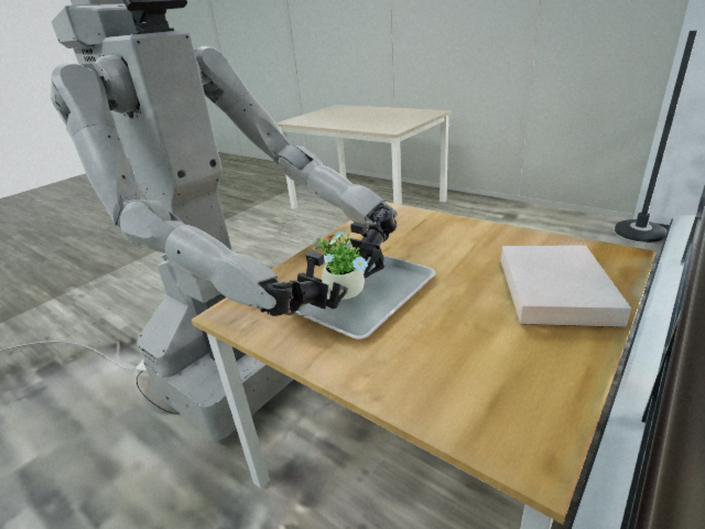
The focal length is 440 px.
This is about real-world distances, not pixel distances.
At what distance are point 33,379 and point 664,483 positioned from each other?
105.07 inches

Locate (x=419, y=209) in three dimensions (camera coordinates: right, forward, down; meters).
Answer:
(0.274, 1.796, -0.224)

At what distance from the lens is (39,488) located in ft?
5.54

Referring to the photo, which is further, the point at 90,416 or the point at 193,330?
the point at 90,416

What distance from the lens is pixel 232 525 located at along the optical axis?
1.50 meters

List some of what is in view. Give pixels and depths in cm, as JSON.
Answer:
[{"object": "pale flat box", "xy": [568, 273], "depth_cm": 118.5}, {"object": "potted plant", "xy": [342, 260], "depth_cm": 119.8}]

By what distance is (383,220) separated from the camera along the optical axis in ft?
4.41

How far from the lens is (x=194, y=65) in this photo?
1306mm

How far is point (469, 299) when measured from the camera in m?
1.22

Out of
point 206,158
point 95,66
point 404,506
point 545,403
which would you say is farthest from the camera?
point 404,506

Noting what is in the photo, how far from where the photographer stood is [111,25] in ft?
4.09

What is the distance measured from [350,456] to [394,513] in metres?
0.27

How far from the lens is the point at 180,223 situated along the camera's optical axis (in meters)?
1.13

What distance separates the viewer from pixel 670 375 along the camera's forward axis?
664 millimetres

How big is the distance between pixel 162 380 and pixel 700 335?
1787mm

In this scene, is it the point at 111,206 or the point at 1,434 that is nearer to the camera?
the point at 111,206

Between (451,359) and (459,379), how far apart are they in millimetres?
65

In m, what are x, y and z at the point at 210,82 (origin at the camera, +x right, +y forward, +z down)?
(-0.476, 1.471, -0.613)
